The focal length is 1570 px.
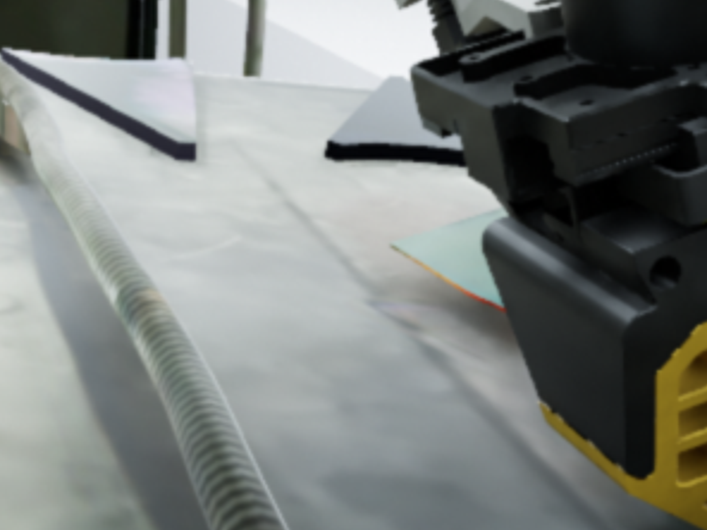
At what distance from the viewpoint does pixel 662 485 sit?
0.286 m

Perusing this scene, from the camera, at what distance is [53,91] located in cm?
60.8

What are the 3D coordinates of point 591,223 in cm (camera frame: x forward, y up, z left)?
(27.1, 0.7, -4.1)

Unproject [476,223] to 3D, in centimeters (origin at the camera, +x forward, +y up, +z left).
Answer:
(43.7, 1.2, -3.4)

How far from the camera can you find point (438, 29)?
36.0cm

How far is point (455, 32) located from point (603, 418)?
0.110m

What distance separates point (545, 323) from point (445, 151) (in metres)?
0.296

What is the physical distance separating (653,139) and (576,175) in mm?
14

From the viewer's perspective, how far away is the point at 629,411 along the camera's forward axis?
0.270 metres

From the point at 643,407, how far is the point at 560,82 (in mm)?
58

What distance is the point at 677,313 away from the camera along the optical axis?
261 millimetres

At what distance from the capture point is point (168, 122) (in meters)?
0.554

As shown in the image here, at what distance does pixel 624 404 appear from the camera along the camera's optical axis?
0.881 ft

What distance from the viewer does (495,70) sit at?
29.3 centimetres
